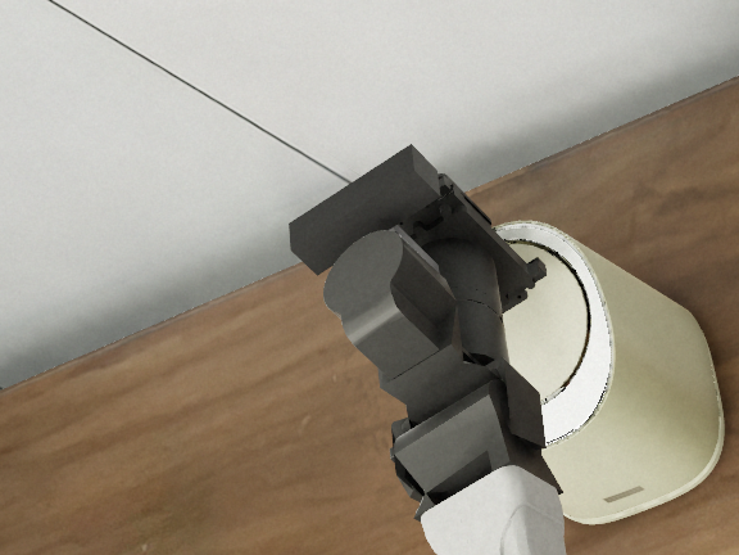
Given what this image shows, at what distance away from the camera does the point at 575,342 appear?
1.84 meters

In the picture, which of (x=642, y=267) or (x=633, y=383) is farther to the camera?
(x=642, y=267)

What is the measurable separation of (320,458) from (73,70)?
321 mm

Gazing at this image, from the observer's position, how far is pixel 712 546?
6.216 feet

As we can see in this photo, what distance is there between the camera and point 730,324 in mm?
1940

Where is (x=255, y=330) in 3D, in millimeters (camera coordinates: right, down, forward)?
(-82, 39, 2162)

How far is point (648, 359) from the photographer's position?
73.09 inches

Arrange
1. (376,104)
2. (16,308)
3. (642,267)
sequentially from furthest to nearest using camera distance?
1. (16,308)
2. (376,104)
3. (642,267)

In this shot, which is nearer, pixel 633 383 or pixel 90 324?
pixel 633 383

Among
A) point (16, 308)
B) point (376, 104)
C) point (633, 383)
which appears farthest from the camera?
point (16, 308)

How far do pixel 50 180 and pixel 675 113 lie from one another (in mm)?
474

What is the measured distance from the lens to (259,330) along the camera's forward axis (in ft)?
7.09

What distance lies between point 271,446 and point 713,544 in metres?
0.37

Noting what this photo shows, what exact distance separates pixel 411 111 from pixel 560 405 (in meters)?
0.39

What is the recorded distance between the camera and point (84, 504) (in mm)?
2201

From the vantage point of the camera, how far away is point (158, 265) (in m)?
2.33

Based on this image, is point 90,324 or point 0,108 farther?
point 90,324

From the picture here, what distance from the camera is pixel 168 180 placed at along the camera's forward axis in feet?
7.26

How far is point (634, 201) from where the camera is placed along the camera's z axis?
2.01 meters

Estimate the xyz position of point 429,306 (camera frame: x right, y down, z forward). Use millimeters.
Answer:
(33, 16, 1668)

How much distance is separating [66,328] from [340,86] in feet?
1.31

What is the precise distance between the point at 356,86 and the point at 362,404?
22.7cm

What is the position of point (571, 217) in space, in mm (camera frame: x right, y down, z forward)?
(138, -41, 2038)
